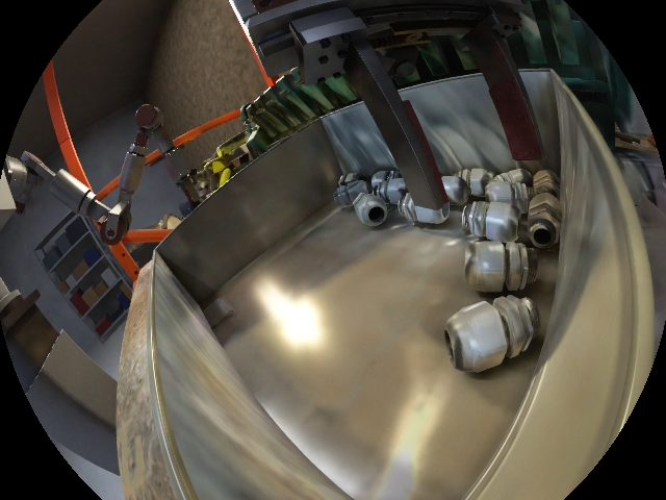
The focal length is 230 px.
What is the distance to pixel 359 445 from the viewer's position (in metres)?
0.08

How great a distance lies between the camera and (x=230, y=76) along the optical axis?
1.31 m

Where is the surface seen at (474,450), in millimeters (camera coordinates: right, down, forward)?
(60, 85, 60)

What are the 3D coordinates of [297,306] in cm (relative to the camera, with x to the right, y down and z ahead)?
(-2.9, 4.6, 18.7)

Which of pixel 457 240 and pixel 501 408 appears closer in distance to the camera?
pixel 501 408

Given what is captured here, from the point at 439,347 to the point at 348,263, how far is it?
4.58 inches

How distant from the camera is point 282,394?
0.12 metres

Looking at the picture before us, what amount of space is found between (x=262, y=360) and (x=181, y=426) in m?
0.12

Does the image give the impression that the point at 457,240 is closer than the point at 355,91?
Yes

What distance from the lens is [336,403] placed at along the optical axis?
4.20 inches

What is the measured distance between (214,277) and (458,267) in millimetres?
260

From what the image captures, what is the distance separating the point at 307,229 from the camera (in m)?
0.31

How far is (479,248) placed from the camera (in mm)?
115

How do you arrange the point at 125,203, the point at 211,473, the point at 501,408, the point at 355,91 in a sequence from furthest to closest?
the point at 125,203 → the point at 355,91 → the point at 501,408 → the point at 211,473

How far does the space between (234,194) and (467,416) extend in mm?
295

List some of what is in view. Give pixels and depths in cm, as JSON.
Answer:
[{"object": "grey fitting", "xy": [376, 214], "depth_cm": 24.3}, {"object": "gland", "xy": [487, 265], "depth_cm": 10.9}]

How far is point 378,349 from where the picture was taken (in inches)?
5.00

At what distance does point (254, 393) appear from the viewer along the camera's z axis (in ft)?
0.42
